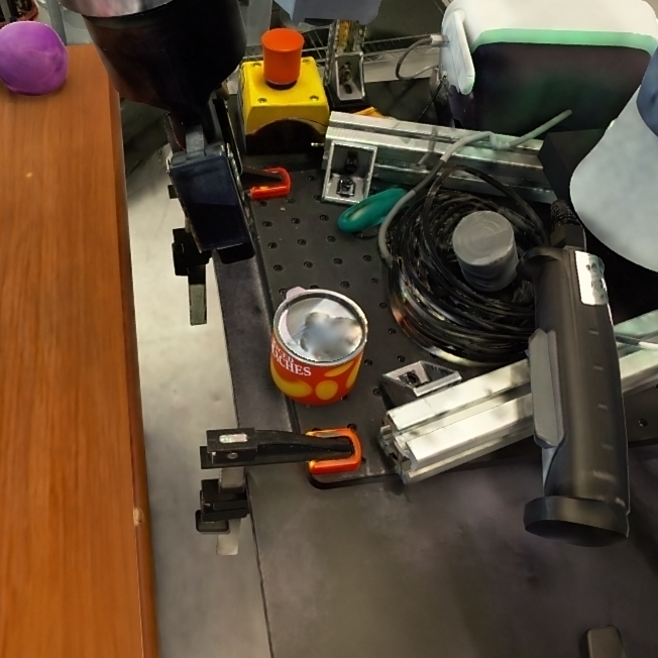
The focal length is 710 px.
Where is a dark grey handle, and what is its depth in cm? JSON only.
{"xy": [567, 315], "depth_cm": 45.8}
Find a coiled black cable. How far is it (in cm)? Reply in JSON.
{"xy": [458, 330], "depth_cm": 51.6}
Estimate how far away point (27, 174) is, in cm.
61.0
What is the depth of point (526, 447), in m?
0.489
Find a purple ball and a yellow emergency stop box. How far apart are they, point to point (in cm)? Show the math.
Purple ball: pixel (37, 45), depth: about 63.6 cm
Yellow emergency stop box: pixel (283, 84), depth: about 65.2 cm
Gap across the image: about 22.3 cm
Depth gap = 65.2 - 63.6 = 1.6 cm
Distance = sqrt(gap across the image^2 + depth gap^2) = sqrt(22.3^2 + 1.6^2) = 22.4 cm
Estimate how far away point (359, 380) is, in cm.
52.2
